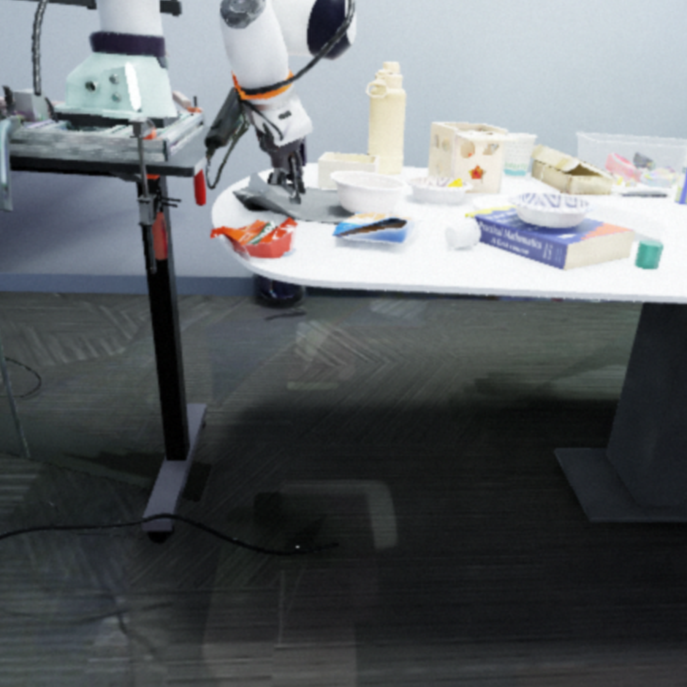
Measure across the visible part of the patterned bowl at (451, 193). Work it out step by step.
True size ≈ 11.8 cm
Opposite edges: (411, 190), (465, 190)
Apparent size = 465 - 411 = 54 px
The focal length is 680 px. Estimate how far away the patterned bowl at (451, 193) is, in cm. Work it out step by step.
Distance from the camera = focal length · true size / apparent size = 680 · 11.8 / 54 = 148.6 cm
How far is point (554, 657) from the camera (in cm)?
134.5
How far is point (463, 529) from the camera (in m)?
1.687
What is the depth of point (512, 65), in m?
2.765
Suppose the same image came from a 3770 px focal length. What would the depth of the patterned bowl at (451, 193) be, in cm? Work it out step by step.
Distance from the camera = focal length · true size / apparent size = 3770 · 11.8 / 54 = 823.8 cm
